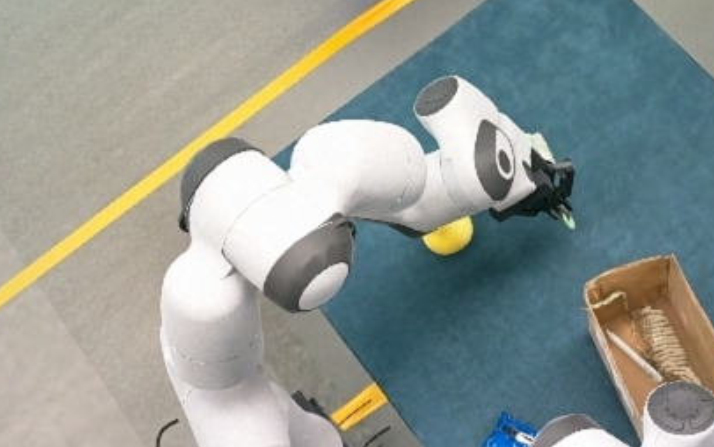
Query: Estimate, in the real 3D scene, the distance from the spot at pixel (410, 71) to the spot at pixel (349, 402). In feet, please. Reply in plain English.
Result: I'd say 2.8 ft.
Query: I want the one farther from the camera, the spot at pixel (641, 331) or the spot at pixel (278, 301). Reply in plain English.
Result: The spot at pixel (641, 331) lies farther out.
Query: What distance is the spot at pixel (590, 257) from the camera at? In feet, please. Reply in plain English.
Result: The spot at pixel (590, 257) sits about 6.6 ft away.
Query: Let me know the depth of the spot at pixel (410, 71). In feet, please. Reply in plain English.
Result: Somewhere near 7.3 ft.
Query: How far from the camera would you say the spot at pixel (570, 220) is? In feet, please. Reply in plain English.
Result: Its depth is about 6.5 ft.
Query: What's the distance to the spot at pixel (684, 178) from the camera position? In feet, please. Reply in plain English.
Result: The depth is 6.6 ft.
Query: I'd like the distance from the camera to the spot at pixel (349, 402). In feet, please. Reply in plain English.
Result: The spot at pixel (349, 402) sits about 9.2 ft away.
